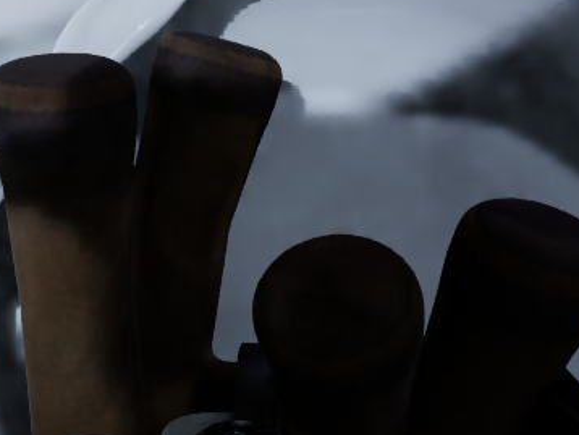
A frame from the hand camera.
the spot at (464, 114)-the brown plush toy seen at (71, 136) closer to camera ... the brown plush toy seen at (71, 136)
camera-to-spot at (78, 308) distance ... 15.7 cm
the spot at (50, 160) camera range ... 14.1 cm
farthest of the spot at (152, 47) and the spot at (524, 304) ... the spot at (152, 47)
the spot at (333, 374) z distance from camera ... 13.2 cm
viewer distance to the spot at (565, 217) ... 15.0 cm
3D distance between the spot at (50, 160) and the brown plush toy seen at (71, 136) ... 0.6 cm
